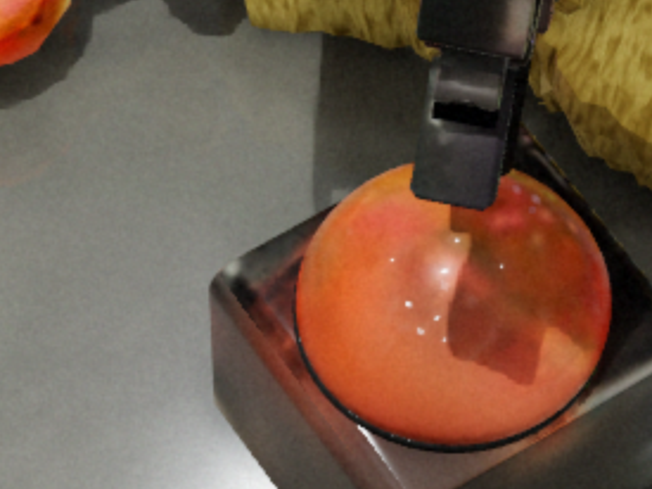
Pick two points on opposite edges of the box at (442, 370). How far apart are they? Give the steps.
Real span ≈ 12.8 cm
Opposite edges: (268, 477), (630, 257)
Apparent span = √((630 − 268)² + (477 − 257)²) = 424 px
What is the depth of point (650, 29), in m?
1.046
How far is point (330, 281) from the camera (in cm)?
94.2
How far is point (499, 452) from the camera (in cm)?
94.6
